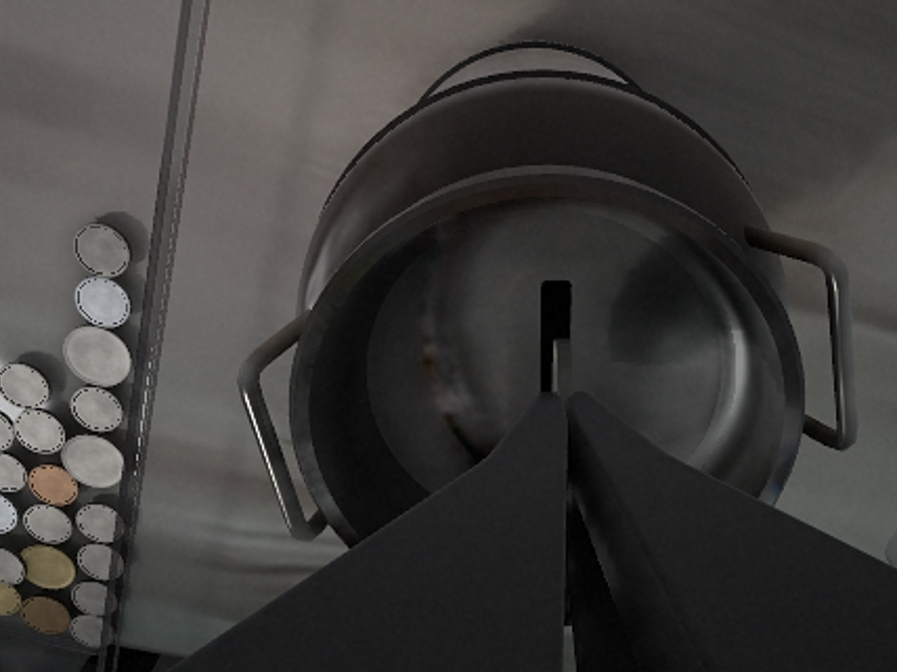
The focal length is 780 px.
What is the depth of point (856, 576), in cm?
4.6
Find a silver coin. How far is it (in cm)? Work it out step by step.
Pixel: (34, 428)
Endpoints: (22, 412), (59, 449)
Size in the image = sqrt((59 - 22)^2 + (449 - 412)^2) = 52 px
Real size ≈ 1.9 cm
Distance from the camera = focal length * real size / size in the image = 780 * 1.9 / 52 = 28.5 cm
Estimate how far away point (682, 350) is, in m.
0.13
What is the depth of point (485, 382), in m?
0.13
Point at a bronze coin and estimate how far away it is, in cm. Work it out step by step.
Pixel: (36, 616)
Endpoints: (23, 602), (68, 624)
Size in the image = sqrt((68 - 23)^2 + (624 - 602)^2) = 50 px
Real size ≈ 2.1 cm
Distance from the camera = focal length * real size / size in the image = 780 * 2.1 / 50 = 32.8 cm
